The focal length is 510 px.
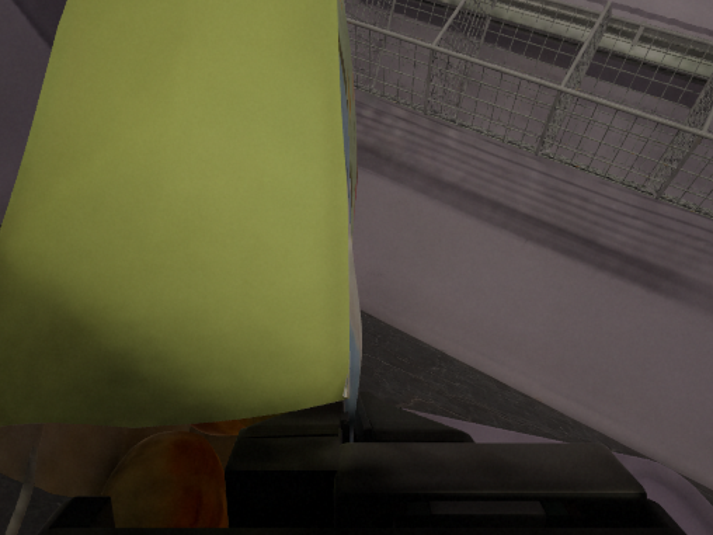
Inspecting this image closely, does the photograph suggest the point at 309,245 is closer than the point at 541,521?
No

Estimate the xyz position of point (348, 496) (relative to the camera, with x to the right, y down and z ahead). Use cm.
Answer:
(-0.1, 3.7, 7.9)

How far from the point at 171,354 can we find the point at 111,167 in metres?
0.071

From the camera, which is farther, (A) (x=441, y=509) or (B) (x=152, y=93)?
(B) (x=152, y=93)

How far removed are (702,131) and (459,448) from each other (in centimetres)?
39.6

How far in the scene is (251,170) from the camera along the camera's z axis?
0.150 metres

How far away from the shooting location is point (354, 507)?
7.9 centimetres

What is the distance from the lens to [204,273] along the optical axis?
13.4cm

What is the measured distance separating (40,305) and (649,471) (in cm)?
58.0

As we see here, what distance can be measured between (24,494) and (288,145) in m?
0.155

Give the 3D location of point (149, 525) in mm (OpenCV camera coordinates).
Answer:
(-94, 117, 221)

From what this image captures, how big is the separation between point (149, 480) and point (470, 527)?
7.92 inches

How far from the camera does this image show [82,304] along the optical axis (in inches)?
5.34

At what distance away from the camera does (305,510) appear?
8.6 centimetres

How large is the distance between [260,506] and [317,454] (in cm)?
1.3

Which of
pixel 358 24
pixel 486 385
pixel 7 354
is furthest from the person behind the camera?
pixel 486 385

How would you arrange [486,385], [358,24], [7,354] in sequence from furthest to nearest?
[486,385], [358,24], [7,354]

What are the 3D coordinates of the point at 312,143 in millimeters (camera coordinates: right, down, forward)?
(-13, -36, 153)

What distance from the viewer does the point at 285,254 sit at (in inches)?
5.21

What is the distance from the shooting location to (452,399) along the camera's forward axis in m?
0.537

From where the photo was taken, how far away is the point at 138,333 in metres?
0.129

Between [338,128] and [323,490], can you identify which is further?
[338,128]

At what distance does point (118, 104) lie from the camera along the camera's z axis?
175 mm
